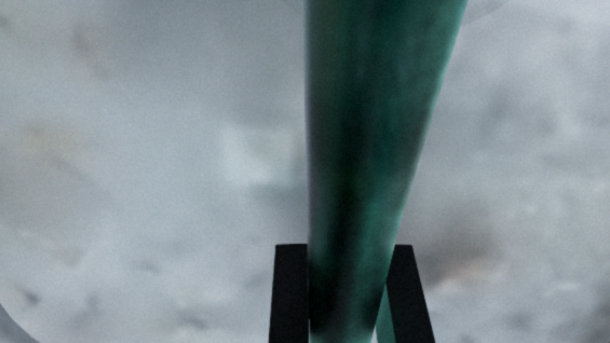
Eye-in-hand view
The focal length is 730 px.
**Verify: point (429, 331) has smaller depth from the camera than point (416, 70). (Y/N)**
N

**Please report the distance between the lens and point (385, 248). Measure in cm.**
Point (385, 248) sits about 11.9 centimeters away.

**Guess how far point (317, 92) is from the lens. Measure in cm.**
Roughly 8.8 centimeters from the viewpoint.

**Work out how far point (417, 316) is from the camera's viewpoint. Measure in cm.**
I'd estimate 12.8 centimeters.

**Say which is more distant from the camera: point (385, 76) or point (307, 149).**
It's point (307, 149).

